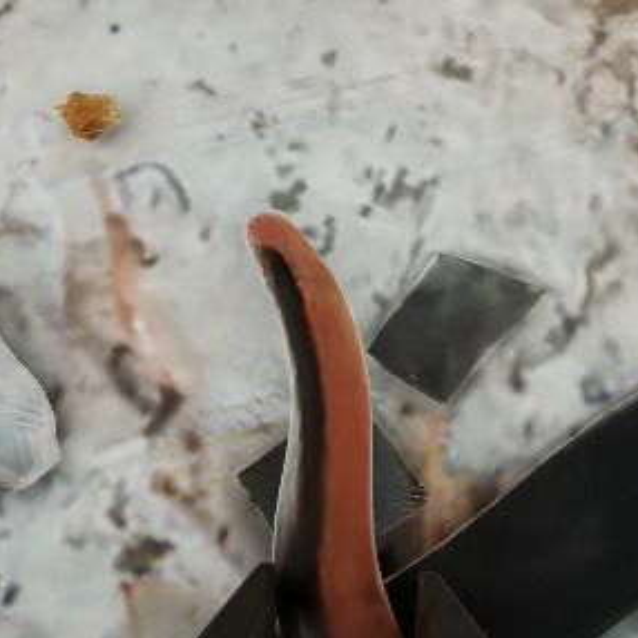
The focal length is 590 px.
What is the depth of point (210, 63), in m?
0.18
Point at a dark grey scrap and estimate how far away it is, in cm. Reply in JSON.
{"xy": [436, 313], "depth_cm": 15.2}
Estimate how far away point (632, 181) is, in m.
0.17
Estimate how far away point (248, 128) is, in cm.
17.2
